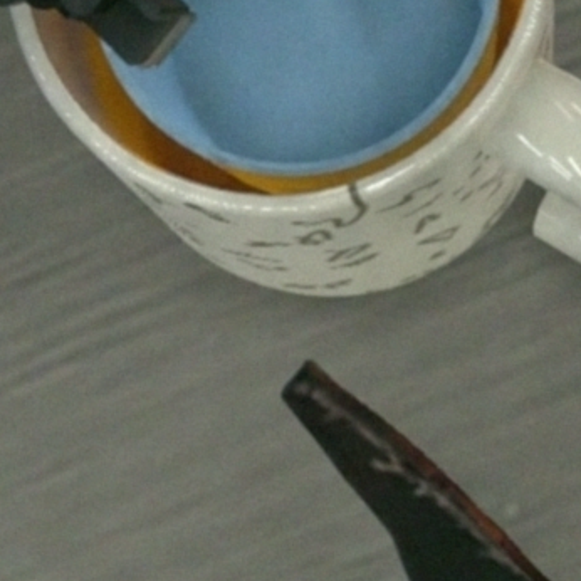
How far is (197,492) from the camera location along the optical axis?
20.04 inches

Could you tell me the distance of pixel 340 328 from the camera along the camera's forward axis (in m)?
0.510

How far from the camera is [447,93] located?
0.397 metres

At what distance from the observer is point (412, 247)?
0.456 metres

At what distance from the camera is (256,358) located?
51.1 cm

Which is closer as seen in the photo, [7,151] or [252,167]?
[252,167]

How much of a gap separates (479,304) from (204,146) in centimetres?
12.3

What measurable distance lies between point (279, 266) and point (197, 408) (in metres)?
0.066

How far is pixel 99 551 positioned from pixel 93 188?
0.076 meters

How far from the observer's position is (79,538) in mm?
510

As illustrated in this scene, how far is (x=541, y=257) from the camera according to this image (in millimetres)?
508

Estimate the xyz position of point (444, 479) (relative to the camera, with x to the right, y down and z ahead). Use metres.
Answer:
(0.019, 0.023, 0.300)

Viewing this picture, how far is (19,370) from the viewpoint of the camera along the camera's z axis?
51.6 centimetres

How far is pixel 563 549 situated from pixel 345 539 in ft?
0.146

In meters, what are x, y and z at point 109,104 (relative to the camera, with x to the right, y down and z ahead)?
(-0.034, -0.035, 0.464)

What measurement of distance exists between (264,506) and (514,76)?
0.146 meters

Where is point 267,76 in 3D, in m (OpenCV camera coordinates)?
(-0.004, -0.040, 0.466)

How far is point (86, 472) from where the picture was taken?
512 millimetres

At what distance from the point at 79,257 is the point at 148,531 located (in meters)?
0.059
